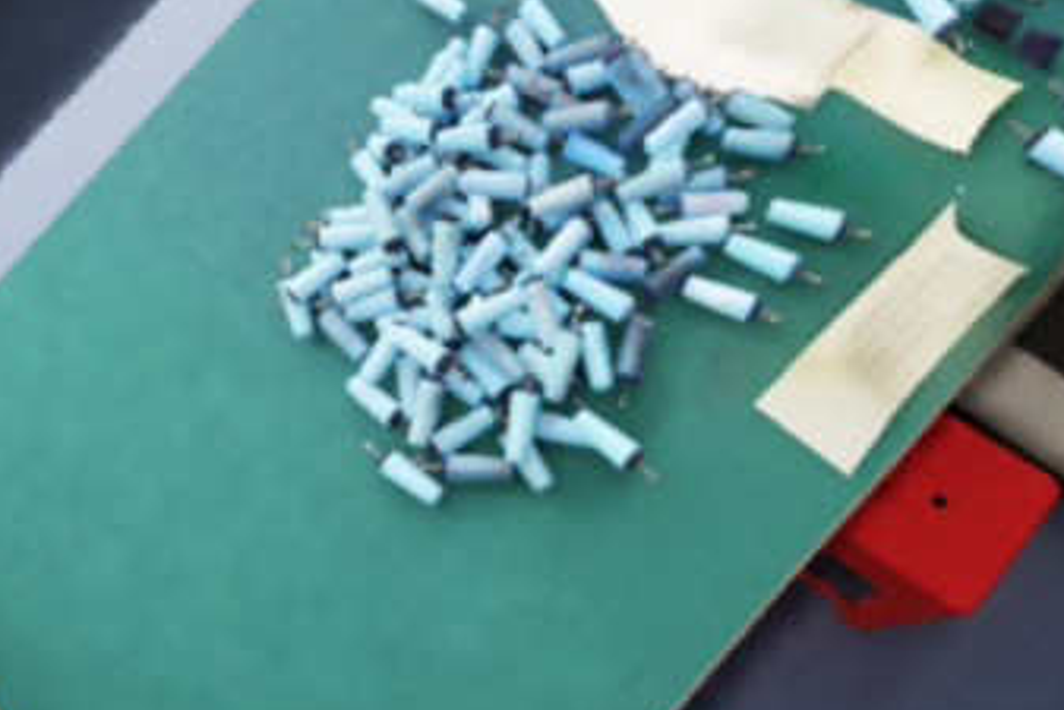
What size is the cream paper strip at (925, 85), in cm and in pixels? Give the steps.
Real size ≈ 18.7 cm
Edges: (860, 47), (984, 119)
Size in pixels = √((984 − 860)² + (119 − 47)²) = 143 px
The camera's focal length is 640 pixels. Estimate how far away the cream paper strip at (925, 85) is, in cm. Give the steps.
Distance from the camera = focal length × real size ÷ size in pixels = 640 × 18.7 ÷ 143 = 83.7 cm
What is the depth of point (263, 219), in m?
1.01
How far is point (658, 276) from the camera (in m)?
0.84
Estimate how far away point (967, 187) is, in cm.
82.5
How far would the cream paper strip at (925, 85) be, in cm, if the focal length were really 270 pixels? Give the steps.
Distance from the camera = focal length × real size ÷ size in pixels = 270 × 18.7 ÷ 143 = 35.3 cm
